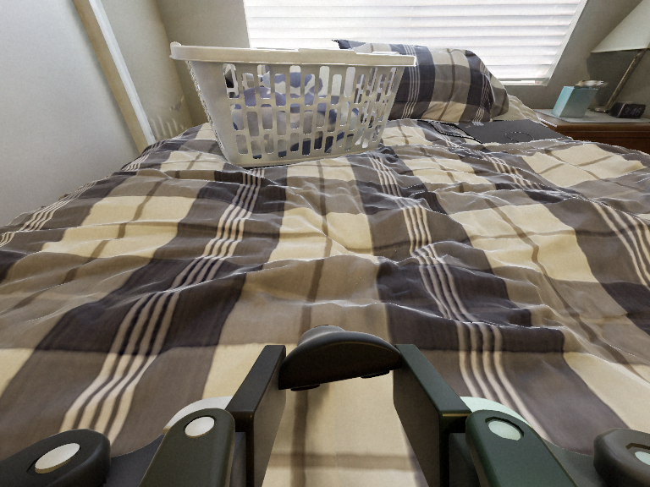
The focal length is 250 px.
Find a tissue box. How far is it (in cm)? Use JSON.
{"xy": [578, 96], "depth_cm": 129.1}
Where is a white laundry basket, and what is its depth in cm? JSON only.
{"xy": [217, 102], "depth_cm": 54.0}
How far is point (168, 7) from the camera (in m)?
1.321
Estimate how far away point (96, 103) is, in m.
1.026
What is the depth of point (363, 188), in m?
0.543
